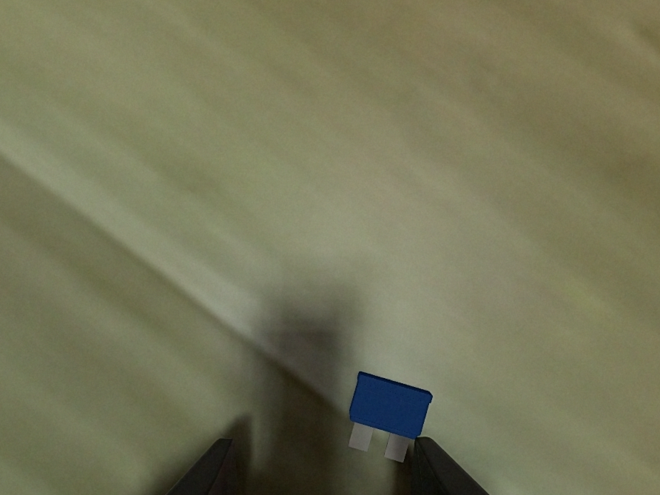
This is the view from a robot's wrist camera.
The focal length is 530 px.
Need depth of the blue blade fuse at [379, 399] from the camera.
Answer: about 127 millimeters
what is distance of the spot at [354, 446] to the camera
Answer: about 128 millimeters
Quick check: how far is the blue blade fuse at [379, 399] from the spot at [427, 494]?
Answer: about 37 millimeters
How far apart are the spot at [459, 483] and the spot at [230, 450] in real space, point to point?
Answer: about 42 millimeters
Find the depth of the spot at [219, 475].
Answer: about 86 millimeters
